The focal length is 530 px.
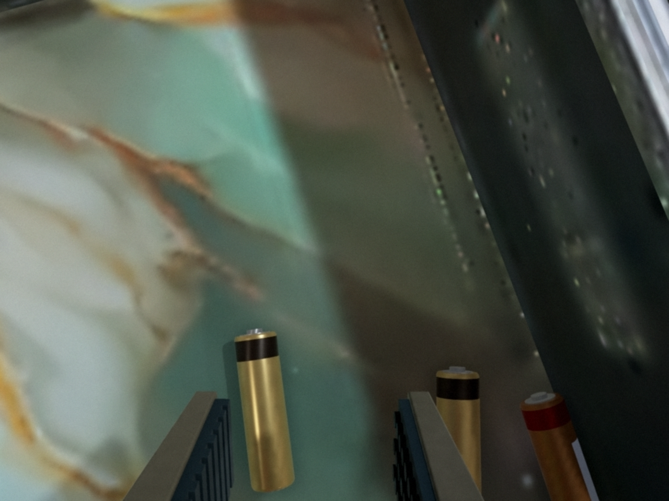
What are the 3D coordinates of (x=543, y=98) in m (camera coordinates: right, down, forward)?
(0.050, -0.036, 0.126)

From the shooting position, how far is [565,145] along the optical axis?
0.406 ft

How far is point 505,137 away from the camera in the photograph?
0.501ft

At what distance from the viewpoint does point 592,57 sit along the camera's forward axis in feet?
0.342

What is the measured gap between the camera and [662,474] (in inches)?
5.09

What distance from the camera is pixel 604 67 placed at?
101 millimetres

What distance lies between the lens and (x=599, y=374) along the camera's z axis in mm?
144

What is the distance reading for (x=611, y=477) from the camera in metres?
0.158

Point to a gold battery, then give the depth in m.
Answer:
(255,389), 0.166 m

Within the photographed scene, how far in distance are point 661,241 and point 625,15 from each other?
0.139 feet

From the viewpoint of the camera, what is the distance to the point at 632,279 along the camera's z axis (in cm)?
11.6

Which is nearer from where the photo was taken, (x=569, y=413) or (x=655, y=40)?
(x=655, y=40)

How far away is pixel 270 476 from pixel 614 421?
100 millimetres

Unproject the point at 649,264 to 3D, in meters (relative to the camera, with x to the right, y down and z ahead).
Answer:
(0.064, 0.003, 0.108)

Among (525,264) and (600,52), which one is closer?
(600,52)

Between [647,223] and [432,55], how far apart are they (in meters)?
0.107

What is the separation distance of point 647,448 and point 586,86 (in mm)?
90

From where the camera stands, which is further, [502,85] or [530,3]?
[502,85]
